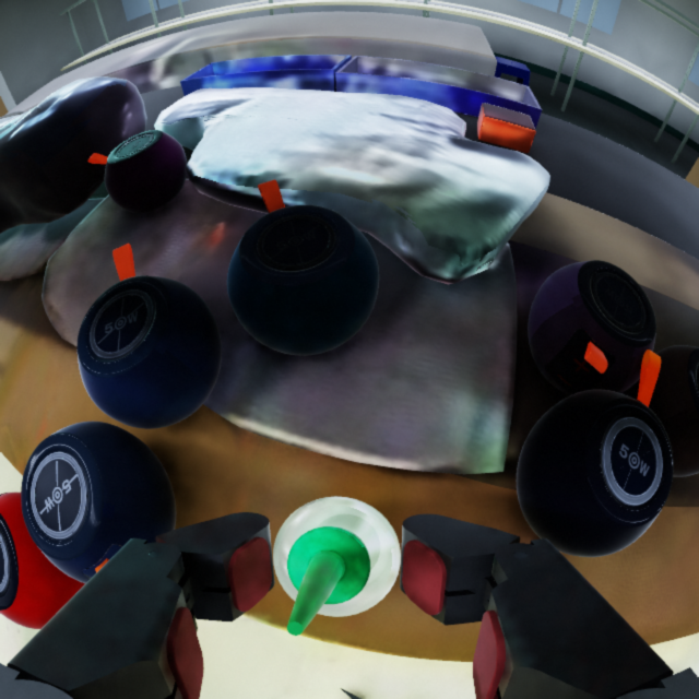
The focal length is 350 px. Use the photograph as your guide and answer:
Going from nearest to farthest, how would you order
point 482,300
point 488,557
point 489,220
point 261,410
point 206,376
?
point 488,557 < point 206,376 < point 261,410 < point 489,220 < point 482,300

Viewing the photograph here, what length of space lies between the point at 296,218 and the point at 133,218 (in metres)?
0.337

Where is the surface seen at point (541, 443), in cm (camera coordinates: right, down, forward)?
(13.3, 6.5, 20.9)

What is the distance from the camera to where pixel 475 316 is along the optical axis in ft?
1.093

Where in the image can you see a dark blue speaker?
(163, 338)

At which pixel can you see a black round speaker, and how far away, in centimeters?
(592,463), 17.0 centimeters

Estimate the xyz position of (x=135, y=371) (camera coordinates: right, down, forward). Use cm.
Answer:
(-14.7, 1.5, 20.8)

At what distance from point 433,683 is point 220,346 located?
34.1 centimetres

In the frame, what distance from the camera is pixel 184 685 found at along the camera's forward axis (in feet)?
0.193

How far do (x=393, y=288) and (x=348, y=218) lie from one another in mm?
91

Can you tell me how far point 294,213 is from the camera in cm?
27.1

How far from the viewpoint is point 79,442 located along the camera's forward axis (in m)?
0.179

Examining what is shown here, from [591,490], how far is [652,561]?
0.204 meters

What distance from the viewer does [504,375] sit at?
0.297 m

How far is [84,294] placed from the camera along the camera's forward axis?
0.358 metres

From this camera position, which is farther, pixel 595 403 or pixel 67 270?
pixel 67 270

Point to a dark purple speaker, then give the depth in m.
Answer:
(588, 317), 0.226 m

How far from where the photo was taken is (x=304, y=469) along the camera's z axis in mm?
269

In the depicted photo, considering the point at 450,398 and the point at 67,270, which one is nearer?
the point at 450,398

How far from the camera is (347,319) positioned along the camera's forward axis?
0.261 metres
